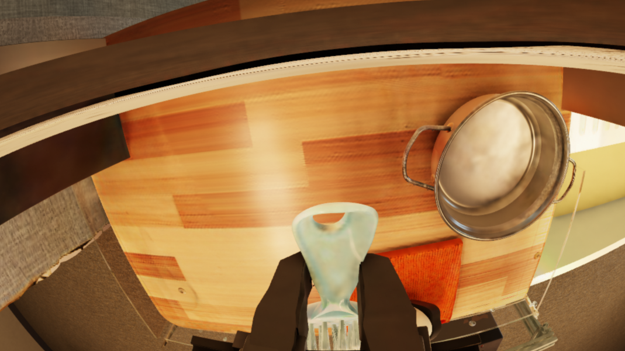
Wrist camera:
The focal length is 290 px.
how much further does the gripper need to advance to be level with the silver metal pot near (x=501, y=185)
Roughly 6.9 cm.
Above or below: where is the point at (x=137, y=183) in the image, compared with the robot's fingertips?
Above.
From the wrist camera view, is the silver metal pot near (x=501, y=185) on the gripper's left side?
no
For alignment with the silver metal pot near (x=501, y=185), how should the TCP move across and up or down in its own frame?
11.8 cm right / 1.3 cm down.
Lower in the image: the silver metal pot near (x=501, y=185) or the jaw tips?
The jaw tips.
